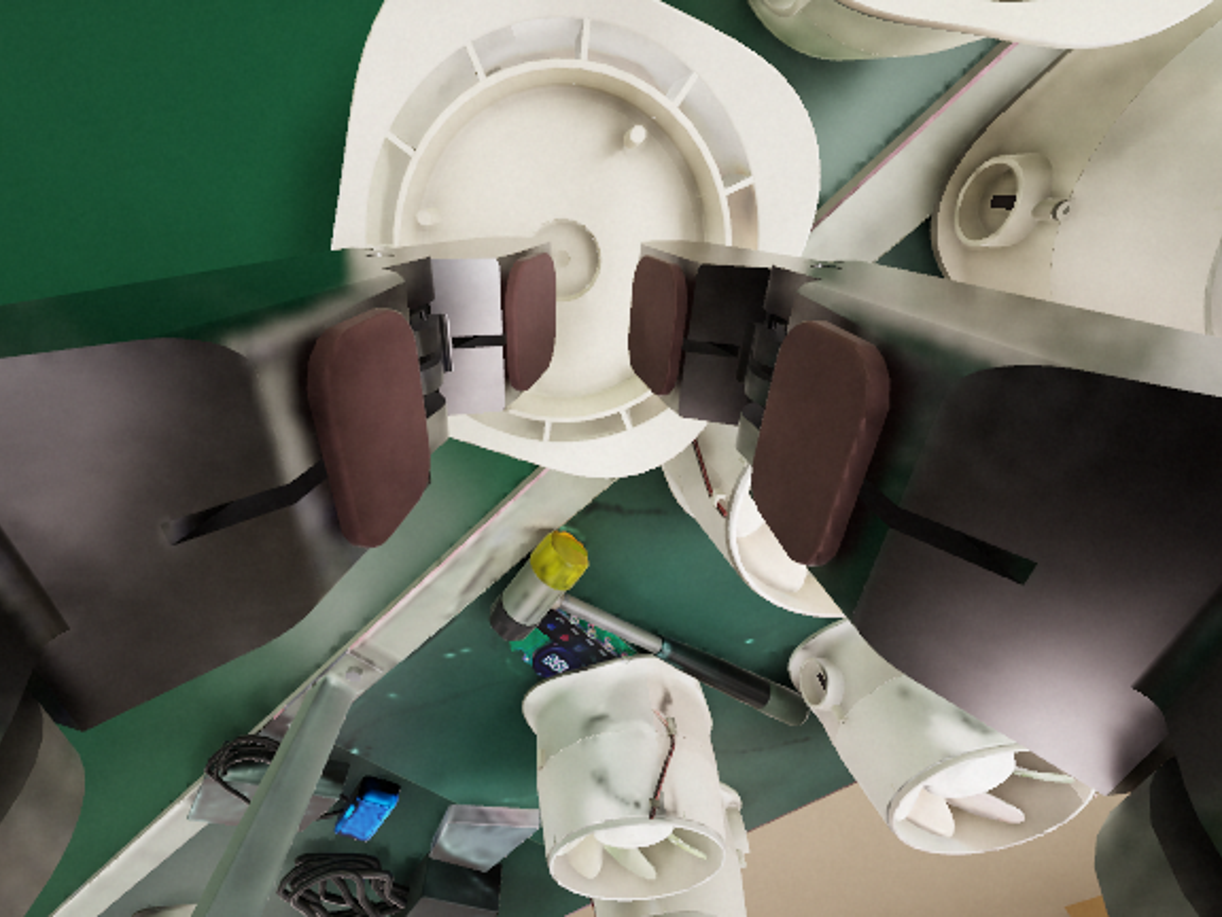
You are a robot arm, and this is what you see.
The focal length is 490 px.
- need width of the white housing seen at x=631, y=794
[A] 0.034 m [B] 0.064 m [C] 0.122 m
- [C]
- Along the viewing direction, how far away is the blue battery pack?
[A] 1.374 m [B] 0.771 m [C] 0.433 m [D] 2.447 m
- [C]
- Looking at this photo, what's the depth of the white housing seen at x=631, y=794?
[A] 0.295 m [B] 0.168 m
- [A]
